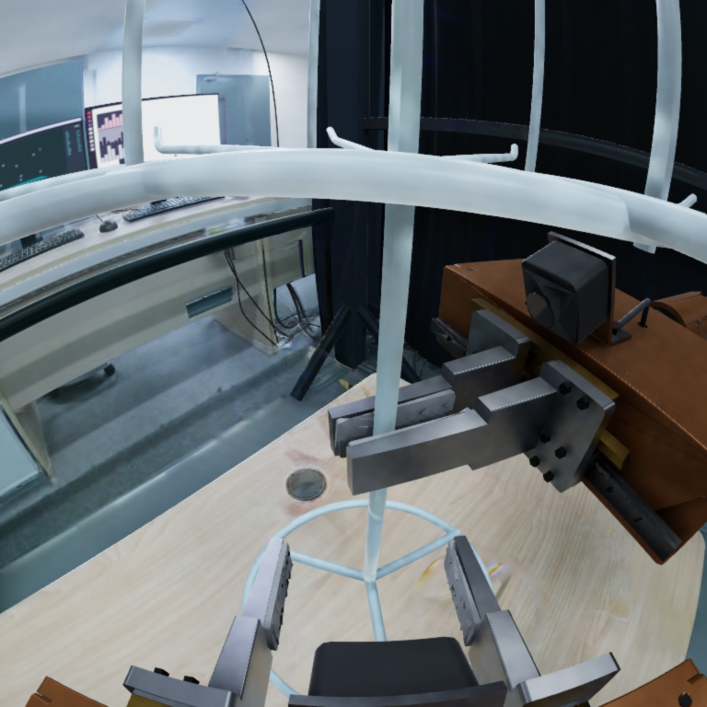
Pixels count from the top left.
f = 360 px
Which is closer: pixel (415, 423), the white wire hook stand at (33, 205)?
=> the white wire hook stand at (33, 205)
In this picture, how far from the camera is pixel (508, 266)?
=> approximately 17.5 centimeters
Tell me the distance from the viewpoint to pixel (642, 372).
=> approximately 9.1 centimeters
Which of the two, pixel (689, 301) or pixel (413, 464), is further from the camera?
=> pixel (689, 301)
How far do you reckon pixel (413, 464) is from the white wire hook stand at (33, 205)?
=> approximately 9.7 centimeters
